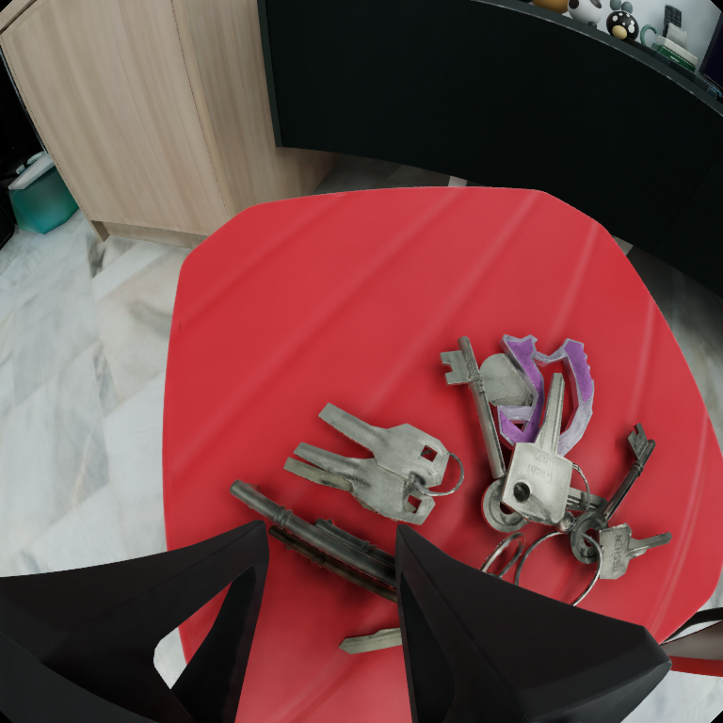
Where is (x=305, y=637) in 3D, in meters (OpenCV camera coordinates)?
(-0.018, 0.090, 0.087)

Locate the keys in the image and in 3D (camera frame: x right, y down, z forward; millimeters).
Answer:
[339, 547], at (-6, 54, 90)

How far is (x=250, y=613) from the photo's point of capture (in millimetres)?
69

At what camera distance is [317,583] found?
3.80 inches

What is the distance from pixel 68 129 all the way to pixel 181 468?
86.5cm

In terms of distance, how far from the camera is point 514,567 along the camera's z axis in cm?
9.8

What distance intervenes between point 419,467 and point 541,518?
4.6 centimetres

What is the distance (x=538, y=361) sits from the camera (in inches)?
5.17

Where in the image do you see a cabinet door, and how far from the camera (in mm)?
(147, 169), 527 mm

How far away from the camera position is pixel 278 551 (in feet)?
0.33

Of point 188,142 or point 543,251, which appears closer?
point 543,251

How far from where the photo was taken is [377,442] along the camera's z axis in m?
0.12

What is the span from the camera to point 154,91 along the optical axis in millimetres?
366

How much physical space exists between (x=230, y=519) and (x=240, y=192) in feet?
2.04

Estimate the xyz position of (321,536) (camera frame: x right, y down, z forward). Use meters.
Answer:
(-0.012, 0.051, 0.092)

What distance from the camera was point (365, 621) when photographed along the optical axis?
91 mm

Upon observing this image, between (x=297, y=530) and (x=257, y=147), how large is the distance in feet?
2.23

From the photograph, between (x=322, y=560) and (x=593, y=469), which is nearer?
(x=322, y=560)

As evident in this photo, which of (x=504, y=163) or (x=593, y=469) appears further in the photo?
(x=504, y=163)
